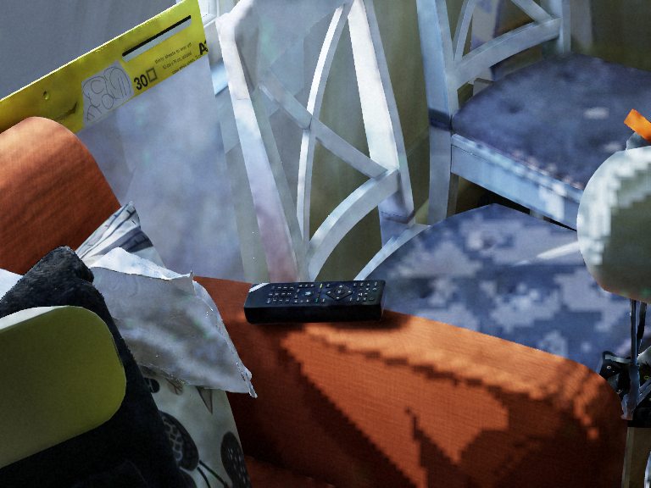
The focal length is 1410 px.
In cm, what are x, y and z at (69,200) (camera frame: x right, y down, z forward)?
(-28.7, -4.9, 158.0)

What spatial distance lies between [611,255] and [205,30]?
4.352 ft

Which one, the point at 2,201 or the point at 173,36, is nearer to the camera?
the point at 2,201

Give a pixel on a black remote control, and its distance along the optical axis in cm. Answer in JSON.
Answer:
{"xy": [264, 296], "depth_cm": 163.7}

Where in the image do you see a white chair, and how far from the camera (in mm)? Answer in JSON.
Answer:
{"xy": [554, 25], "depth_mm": 2618}

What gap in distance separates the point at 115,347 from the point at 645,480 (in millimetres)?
790

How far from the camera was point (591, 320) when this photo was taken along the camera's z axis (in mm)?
1913

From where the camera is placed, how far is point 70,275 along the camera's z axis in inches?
48.95

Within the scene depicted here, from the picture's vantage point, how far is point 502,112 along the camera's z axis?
244.1cm

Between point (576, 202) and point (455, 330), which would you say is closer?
point (455, 330)

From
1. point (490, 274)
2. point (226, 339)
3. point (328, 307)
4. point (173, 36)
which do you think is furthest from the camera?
point (490, 274)

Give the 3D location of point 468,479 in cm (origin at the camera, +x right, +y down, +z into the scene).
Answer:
(16.1, 26.6, 158.9)

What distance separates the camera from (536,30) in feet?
8.50

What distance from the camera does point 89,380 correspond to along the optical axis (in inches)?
13.11

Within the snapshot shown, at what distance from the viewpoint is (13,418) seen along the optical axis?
0.33m

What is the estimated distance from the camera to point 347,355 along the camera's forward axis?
1.60 metres

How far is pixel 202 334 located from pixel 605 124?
115.3cm

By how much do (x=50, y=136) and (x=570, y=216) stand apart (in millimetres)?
1008

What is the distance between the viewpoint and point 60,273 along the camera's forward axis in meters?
1.25
